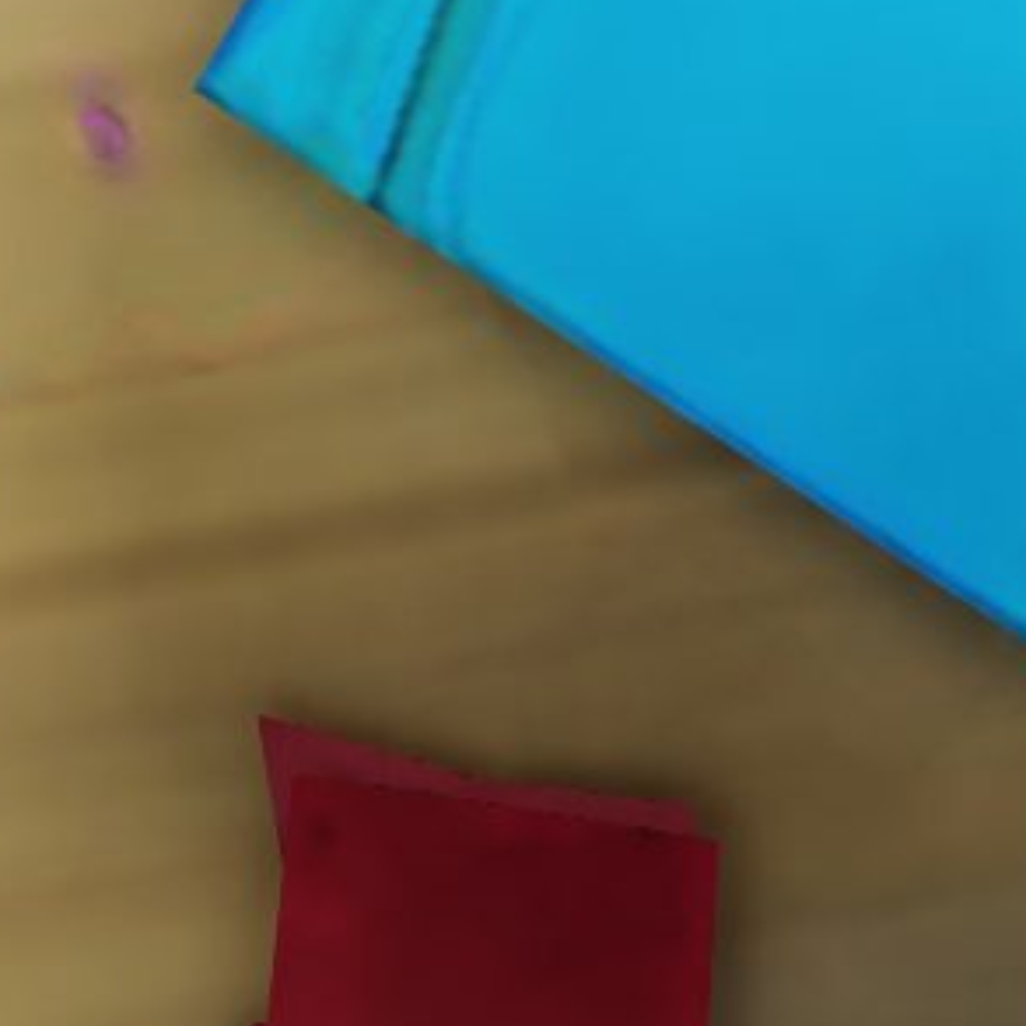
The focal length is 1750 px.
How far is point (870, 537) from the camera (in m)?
0.15
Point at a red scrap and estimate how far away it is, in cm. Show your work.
Location: (397, 1024)
Endpoints: (273, 949), (710, 995)
Apparent size = sqrt((710 - 273)^2 + (995 - 949)^2) = 439 px
Real size: about 4.1 cm
Distance from the camera = focal length * real size / apparent size = 1750 * 4.1 / 439 = 16.3 cm
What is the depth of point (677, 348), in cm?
14.4
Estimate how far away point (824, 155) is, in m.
0.14
